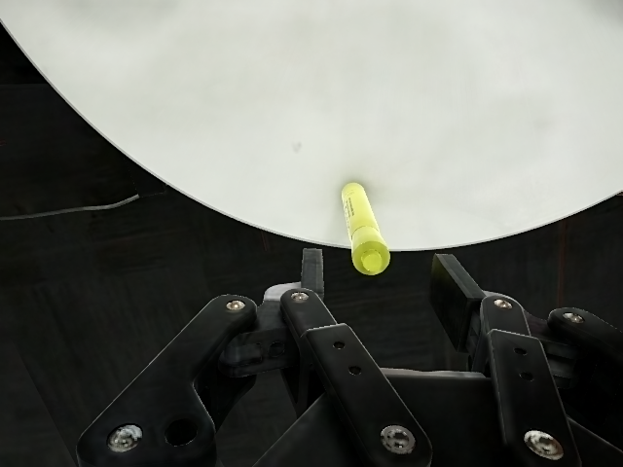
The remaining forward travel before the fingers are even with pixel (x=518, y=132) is 0.137 m.
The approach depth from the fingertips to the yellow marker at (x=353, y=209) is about 0.077 m.
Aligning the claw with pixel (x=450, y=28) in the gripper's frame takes 0.064 m right and 0.104 m up.
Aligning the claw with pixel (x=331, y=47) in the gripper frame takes 0.012 m left and 0.093 m up.
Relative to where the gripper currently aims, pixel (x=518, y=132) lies 0.120 m right and 0.039 m up.
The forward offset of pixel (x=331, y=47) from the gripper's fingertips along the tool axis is 0.140 m.
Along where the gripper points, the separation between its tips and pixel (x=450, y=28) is 0.138 m.
